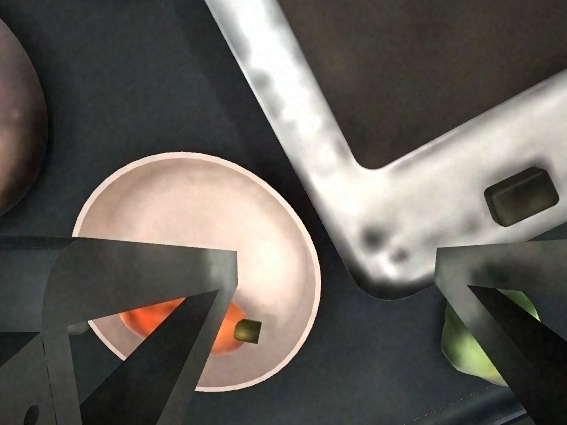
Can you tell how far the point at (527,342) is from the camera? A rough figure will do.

0.08m

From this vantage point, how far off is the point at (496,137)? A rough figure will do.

0.16m

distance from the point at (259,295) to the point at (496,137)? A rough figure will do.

0.14m

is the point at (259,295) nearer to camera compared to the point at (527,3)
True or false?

false

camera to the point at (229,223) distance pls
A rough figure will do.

0.21m

